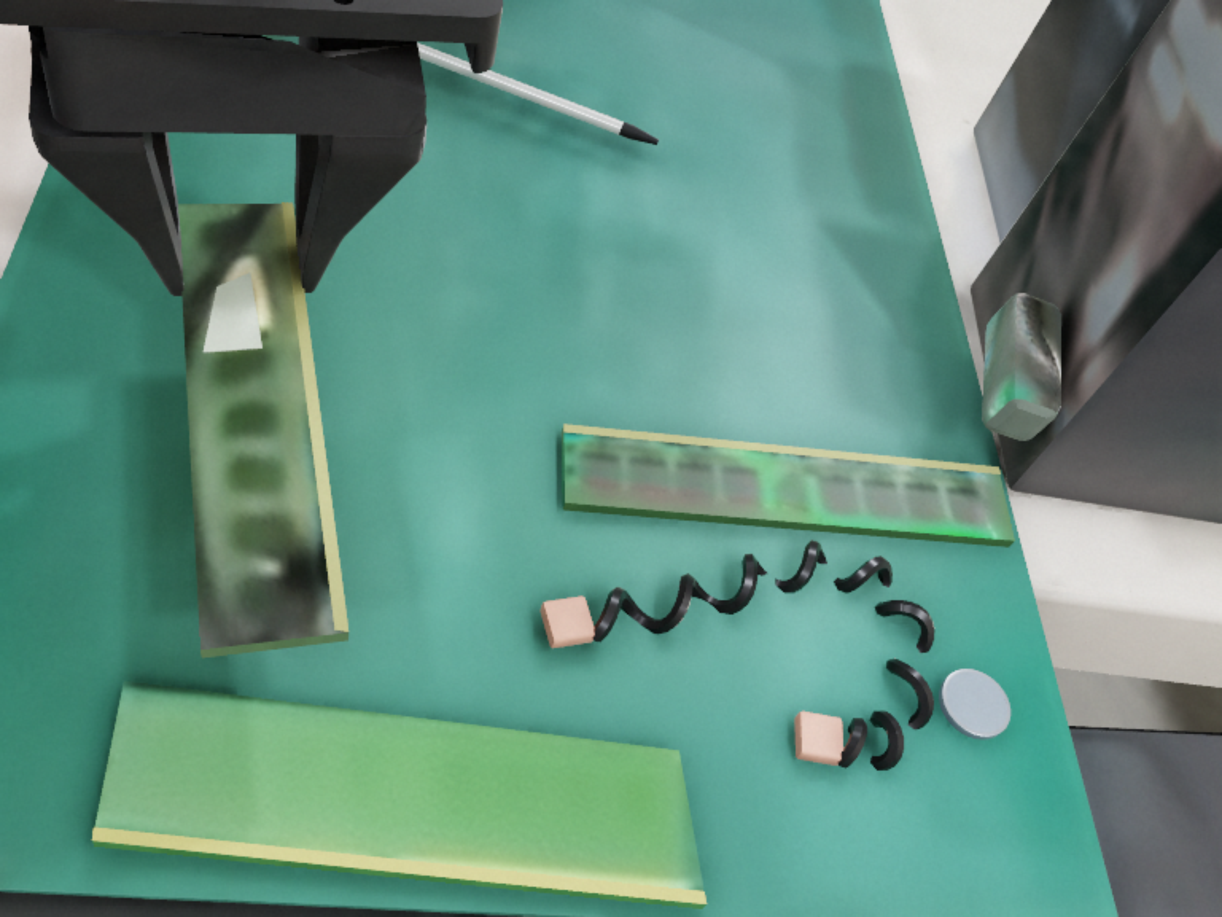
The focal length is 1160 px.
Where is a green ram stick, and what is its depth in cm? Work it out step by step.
Position in the image: (253, 365)
Edge pixels: (189, 431), (321, 424)
Span in the image = √((321 - 189)² + (431 - 424)²) = 132 px
Real span ≈ 3.0 cm
Depth = focal length × real span / span in the image = 1160 × 3.0 / 132 = 26.4 cm
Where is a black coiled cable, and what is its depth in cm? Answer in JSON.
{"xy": [560, 620], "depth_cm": 30.0}
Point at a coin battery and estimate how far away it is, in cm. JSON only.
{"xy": [982, 718], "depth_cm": 31.5}
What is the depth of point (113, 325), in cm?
33.4
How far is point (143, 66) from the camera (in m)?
0.215
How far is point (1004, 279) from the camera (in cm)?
40.2
